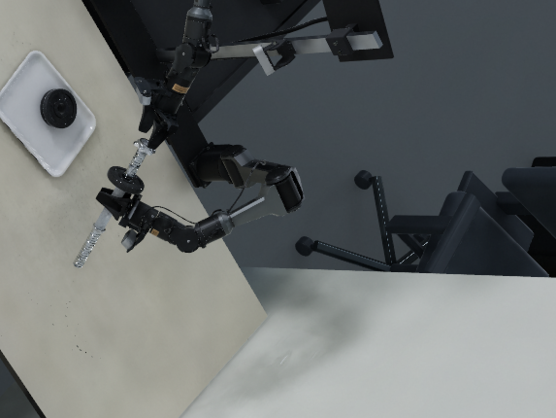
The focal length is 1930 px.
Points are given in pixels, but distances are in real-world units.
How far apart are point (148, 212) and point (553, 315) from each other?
969 mm

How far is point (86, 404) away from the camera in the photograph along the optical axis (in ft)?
15.279

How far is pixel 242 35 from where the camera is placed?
16.412 feet

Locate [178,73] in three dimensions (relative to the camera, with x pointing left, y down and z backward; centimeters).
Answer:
(22.4, -30.4, -432.3)

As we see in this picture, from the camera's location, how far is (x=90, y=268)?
4.663 m

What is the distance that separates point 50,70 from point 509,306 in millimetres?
1226

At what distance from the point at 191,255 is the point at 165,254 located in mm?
89

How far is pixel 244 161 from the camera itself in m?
4.717

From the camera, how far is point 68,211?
461.4 centimetres

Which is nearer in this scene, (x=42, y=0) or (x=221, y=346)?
(x=42, y=0)

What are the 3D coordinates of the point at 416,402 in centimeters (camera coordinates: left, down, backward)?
(-31.9, 44.5, -444.1)

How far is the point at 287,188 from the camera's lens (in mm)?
4494

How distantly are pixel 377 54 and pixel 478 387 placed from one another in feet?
2.578

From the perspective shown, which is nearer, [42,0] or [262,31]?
[42,0]

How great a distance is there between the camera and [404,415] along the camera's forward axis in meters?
4.422

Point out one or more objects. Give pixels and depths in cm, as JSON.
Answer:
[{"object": "silver dumbbell bar", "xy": [106, 213], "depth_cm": 448.6}, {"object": "black cable", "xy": [293, 28], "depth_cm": 452.0}, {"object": "black plate", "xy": [117, 171], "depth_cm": 446.7}, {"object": "office chair", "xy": [466, 251], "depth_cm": 617.8}, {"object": "white tray", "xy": [20, 94], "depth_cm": 450.7}]

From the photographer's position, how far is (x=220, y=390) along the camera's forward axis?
488.5 cm
